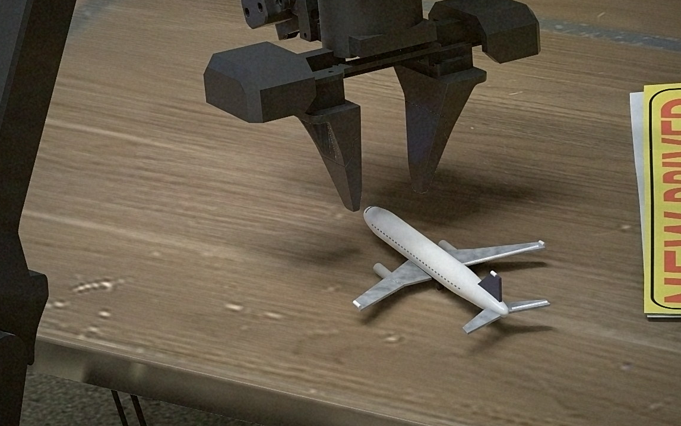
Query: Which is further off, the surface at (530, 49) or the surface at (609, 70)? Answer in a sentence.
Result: That's the surface at (609, 70).
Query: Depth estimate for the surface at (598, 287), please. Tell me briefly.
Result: About 1.31m from the camera.
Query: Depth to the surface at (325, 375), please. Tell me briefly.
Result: Around 1.24m.
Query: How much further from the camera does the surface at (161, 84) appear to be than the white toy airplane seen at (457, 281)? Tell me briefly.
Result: About 0.26m.
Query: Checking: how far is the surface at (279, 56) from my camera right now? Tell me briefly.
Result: Looks like 1.28m.
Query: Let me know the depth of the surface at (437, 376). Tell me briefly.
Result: Close to 1.23m.
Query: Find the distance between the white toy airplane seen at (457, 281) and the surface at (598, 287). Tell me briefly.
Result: Just about 0.08m.
